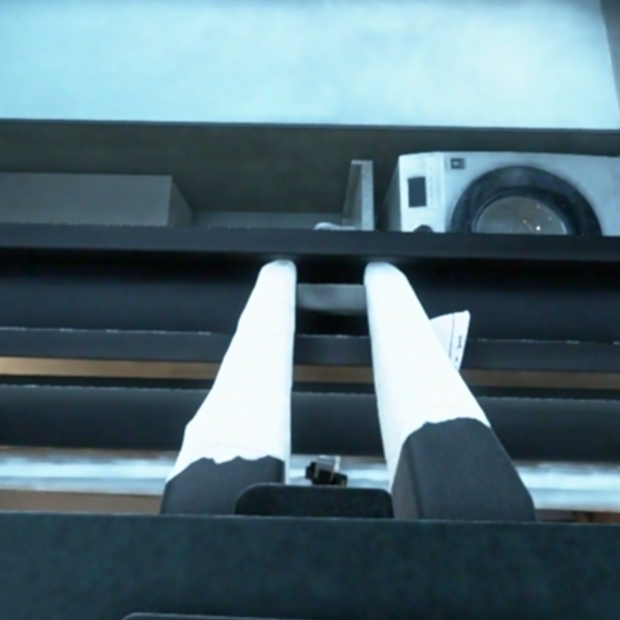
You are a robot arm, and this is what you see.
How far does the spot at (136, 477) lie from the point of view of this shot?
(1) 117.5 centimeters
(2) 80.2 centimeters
1
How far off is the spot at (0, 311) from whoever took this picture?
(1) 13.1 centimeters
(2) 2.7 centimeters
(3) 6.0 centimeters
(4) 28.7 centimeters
1
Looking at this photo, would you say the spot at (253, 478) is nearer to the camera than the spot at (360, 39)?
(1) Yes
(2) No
1
